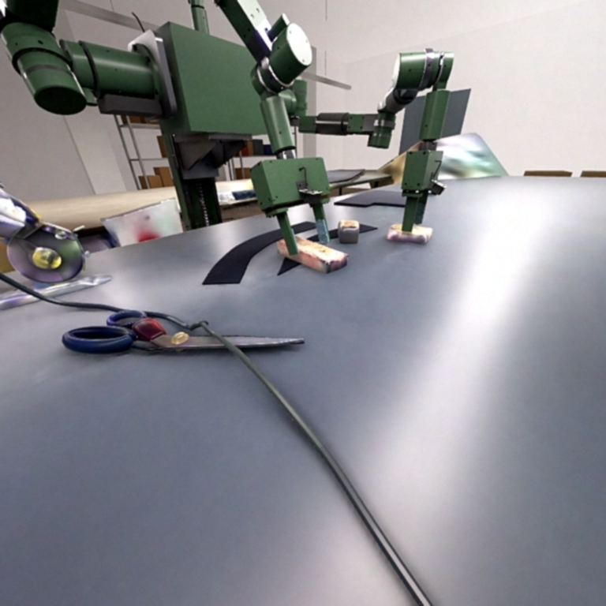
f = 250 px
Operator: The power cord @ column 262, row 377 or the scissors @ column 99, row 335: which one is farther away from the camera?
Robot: the scissors
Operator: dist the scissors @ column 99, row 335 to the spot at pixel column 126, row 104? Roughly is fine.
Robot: 58 centimeters
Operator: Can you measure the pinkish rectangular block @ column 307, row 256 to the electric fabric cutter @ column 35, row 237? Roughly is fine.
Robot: 44 centimeters
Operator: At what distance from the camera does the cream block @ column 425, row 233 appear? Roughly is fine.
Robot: 60 centimeters
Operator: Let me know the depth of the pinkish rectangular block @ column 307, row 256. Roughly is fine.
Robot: 49 centimeters
